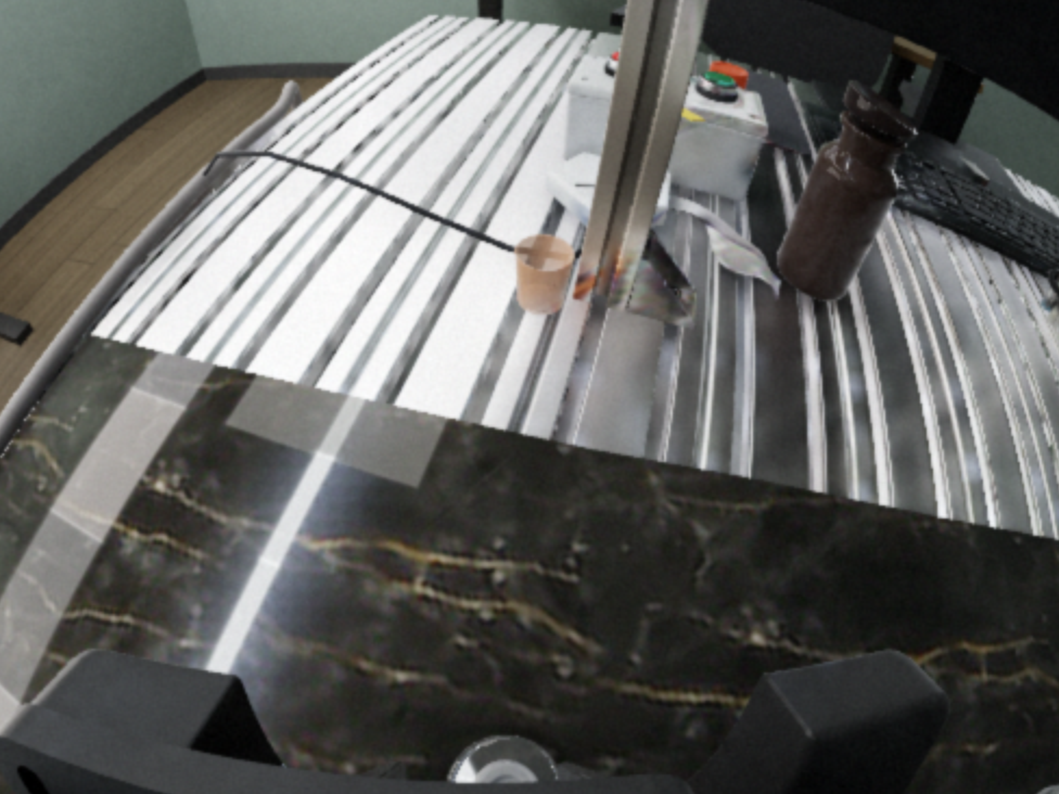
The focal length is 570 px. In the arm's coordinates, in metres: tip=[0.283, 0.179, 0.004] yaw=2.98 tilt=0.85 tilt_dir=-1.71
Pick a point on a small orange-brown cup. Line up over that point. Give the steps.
Small orange-brown cup: at (539, 289)
Spot straight below the gripper: (481, 775)
Error right in the image ≈ 0.026 m
Error up in the image ≈ 0.207 m
Image right, in the arm's axes = (cos(yaw), sin(yaw)) = (cos(2.98), sin(2.98)) = (-0.987, 0.161)
Image up, in the arm's axes = (-sin(yaw), cos(yaw)) = (-0.161, -0.987)
Move = error right × image right + error up × image up = 0.026 × (-0.987, 0.161) + 0.207 × (-0.161, -0.987) = (-0.059, -0.200) m
New position = tip + move = (0.283, 0.179) + (-0.059, -0.200) = (0.224, -0.021) m
Distance to move = √((-0.059)² + (-0.200)²) = 0.209 m
Already lined up (within 0.02 m)? 0.209 ≥ 0.02, so no
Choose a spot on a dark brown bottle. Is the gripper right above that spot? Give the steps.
Dark brown bottle: at (830, 248)
Spot straight below the gripper: (481, 775)
Error right in the image ≈ 0.192 m
Error up in the image ≈ 0.232 m
Image right, in the arm's axes = (cos(yaw), sin(yaw)) = (cos(2.98), sin(2.98)) = (-0.987, 0.161)
Image up, in the arm's axes = (-sin(yaw), cos(yaw)) = (-0.161, -0.987)
Move = error right × image right + error up × image up = 0.192 × (-0.987, 0.161) + 0.232 × (-0.161, -0.987) = (-0.227, -0.198) m
New position = tip + move = (0.283, 0.179) + (-0.227, -0.198) = (0.056, -0.019) m
Distance to move = √((-0.227)² + (-0.198)²) = 0.301 m
Lined up (within 0.02 m)? 0.301 ≥ 0.02, so no
